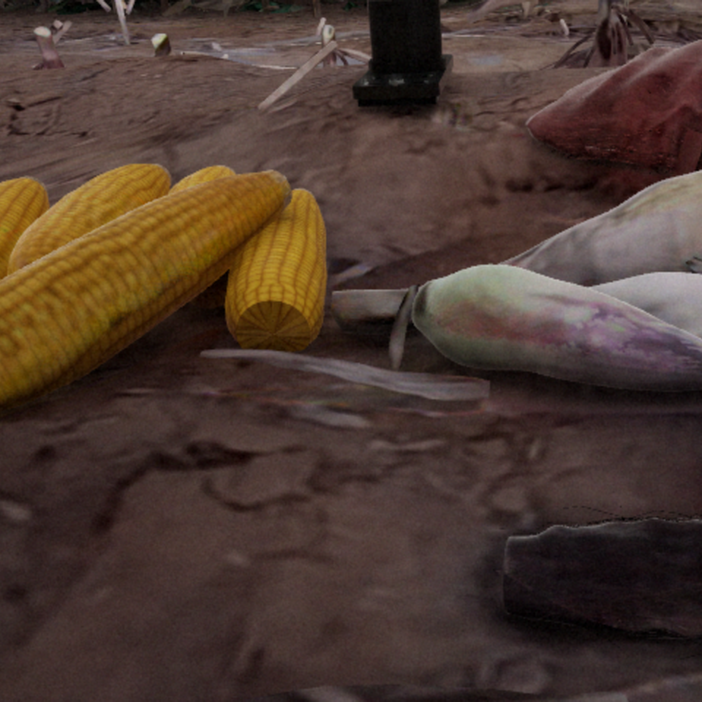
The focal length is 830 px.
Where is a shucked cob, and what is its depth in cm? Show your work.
Pixel: (164, 261)
Edges: (99, 227), (153, 327)
Size in pixels = √((153 - 99)² + (327 - 227)²) = 114 px
Physical size ≈ 5.1 cm
Distance = focal length · physical size / size in pixels = 830 · 5.1 / 114 = 37.1 cm
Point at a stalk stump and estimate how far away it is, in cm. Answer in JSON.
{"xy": [612, 15], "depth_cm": 81.9}
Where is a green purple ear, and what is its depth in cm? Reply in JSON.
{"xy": [465, 304], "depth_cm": 33.6}
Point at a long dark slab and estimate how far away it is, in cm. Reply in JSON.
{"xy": [625, 569], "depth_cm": 22.5}
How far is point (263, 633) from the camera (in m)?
0.220
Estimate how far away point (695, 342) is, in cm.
29.9
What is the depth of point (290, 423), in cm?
32.0
